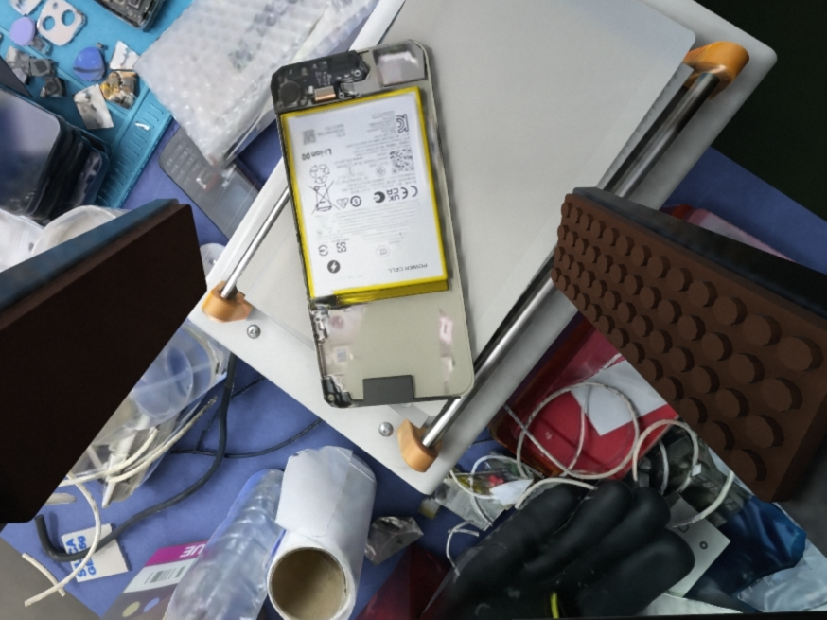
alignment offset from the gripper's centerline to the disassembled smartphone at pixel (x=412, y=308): Right by 2 centimetres and down by 7 centimetres
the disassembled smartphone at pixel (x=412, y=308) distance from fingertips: 10 centimetres
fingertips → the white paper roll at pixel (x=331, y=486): 24 centimetres
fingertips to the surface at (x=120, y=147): 33 centimetres
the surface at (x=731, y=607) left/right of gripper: Right
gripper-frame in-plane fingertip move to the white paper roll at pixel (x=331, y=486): Left by 3 centimetres and down by 22 centimetres
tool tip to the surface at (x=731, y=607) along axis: 7 centimetres
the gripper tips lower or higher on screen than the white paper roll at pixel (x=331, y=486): Higher
